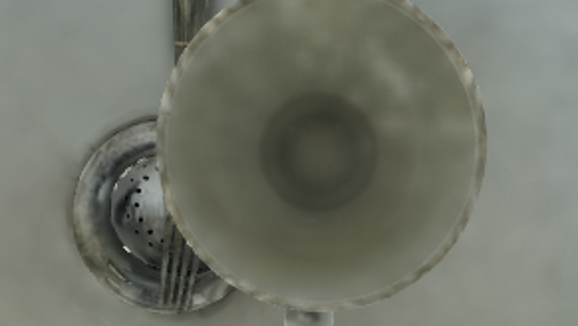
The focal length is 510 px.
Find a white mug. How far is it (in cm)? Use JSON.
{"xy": [279, 116], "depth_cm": 27.7}
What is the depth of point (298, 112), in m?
0.281
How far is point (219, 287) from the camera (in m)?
0.303
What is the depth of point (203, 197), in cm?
18.4
